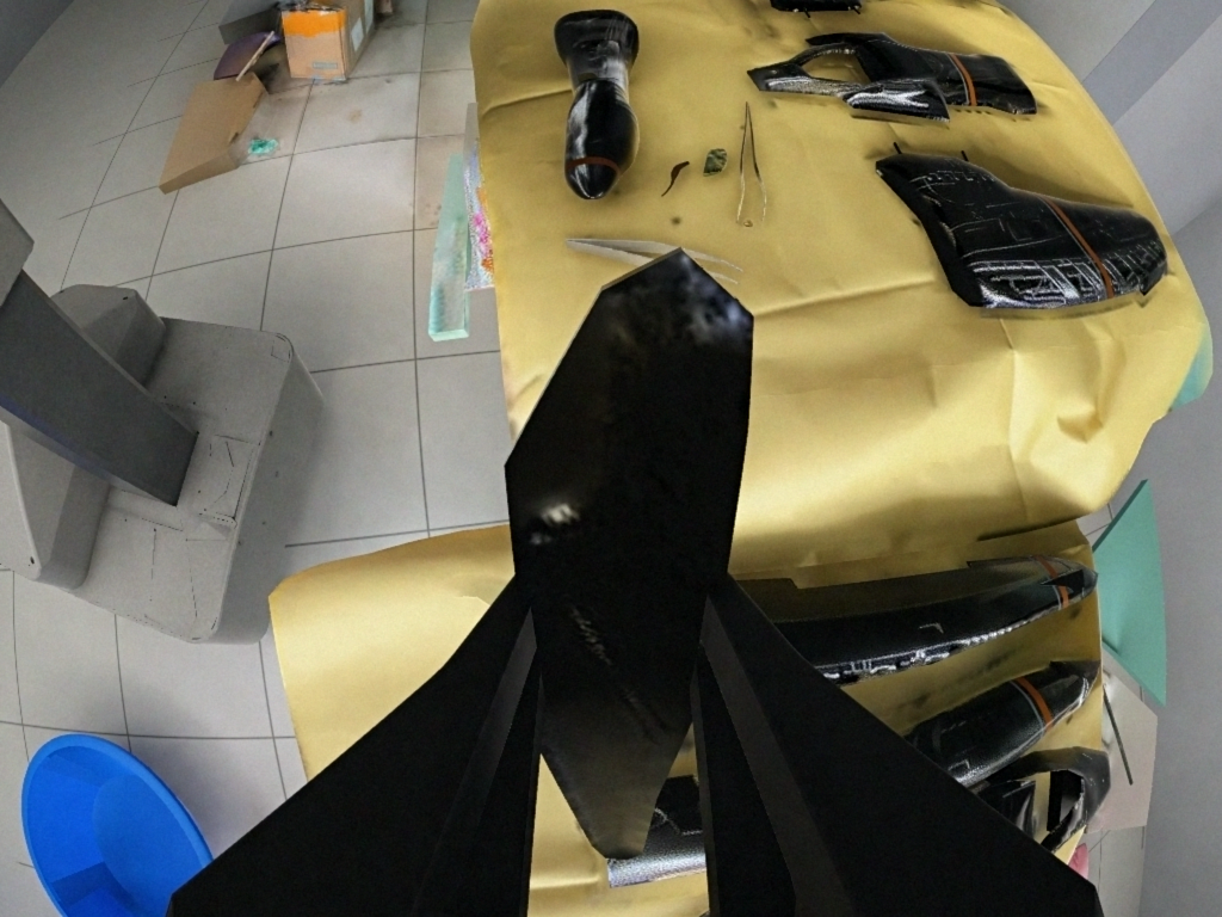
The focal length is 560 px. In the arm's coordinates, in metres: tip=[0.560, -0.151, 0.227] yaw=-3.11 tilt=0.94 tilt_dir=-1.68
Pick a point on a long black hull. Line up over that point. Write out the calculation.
Long black hull: at (1044, 693)
Going straight down, the gripper lands at: (540, 619)
Offset right in the picture ≈ 0.293 m
Offset up in the picture ≈ -0.065 m
Picture right, in the arm's axes = (cos(yaw), sin(yaw)) = (cos(-3.11), sin(-3.11)) = (-1.000, -0.032)
Picture up, in the arm's axes = (-sin(yaw), cos(yaw)) = (0.032, -1.000)
Move = offset right × picture right + offset up × picture up = 0.293 × (-1.000, -0.032) + (-0.065) × (0.032, -1.000) = (-0.295, 0.056) m
New position = tip + move = (0.560, -0.151) + (-0.295, 0.056) = (0.265, -0.095) m
Distance to move = √((-0.295)² + 0.056²) = 0.300 m
Already lined up (within 0.02 m)? 0.300 ≥ 0.02, so no
